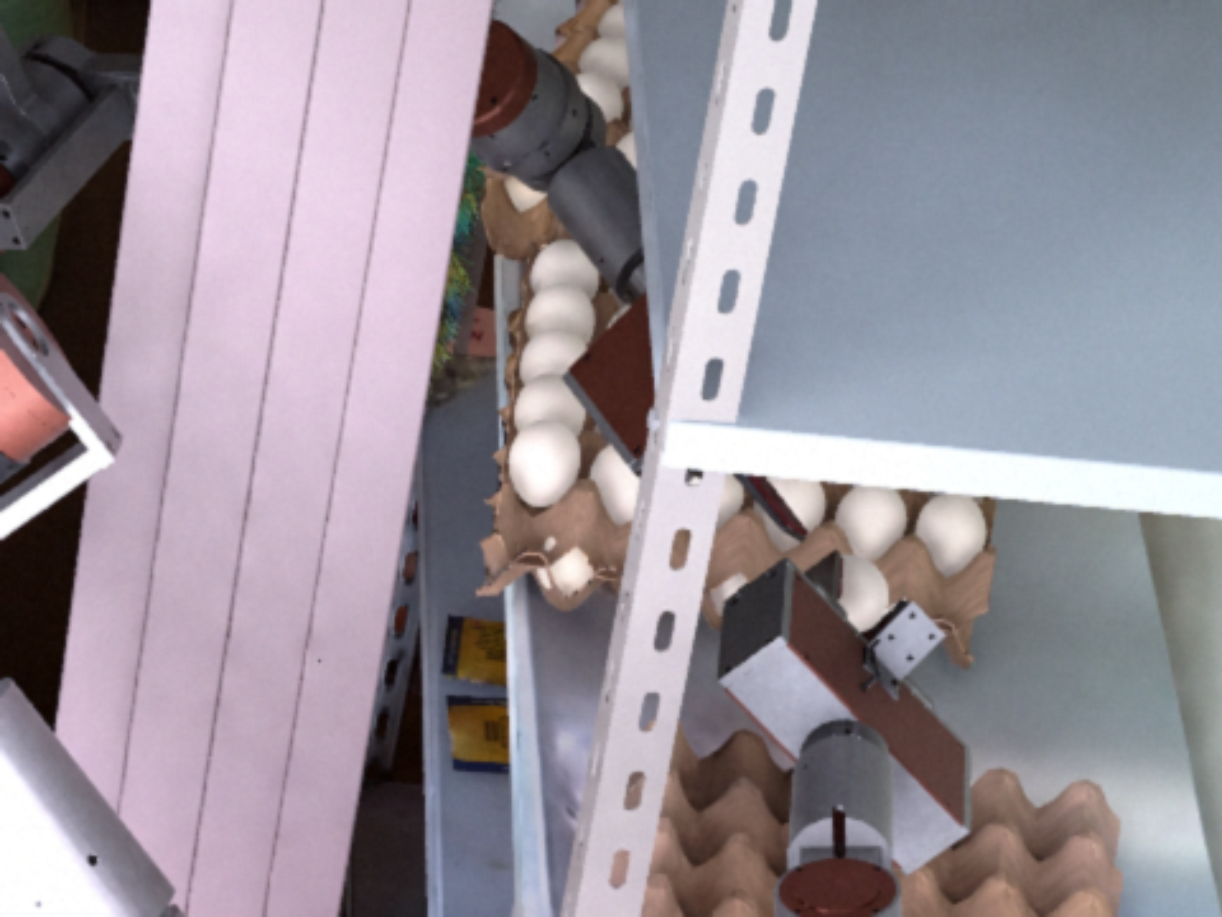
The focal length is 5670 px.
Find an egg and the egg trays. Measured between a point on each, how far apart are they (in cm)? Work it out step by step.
Egg: pixel (543, 462), depth ≈ 331.8 cm
Egg trays: pixel (561, 587), depth ≈ 334.0 cm
Difference across the image ≈ 7.4 cm
Depth difference = 334.0 − 331.8 = 2.2 cm
Distance = √(difference across the image² + depth difference²) = √(7.4² + 2.2²) = 7.7 cm
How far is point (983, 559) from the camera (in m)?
3.337
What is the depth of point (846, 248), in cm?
287.3
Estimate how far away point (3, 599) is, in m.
4.907
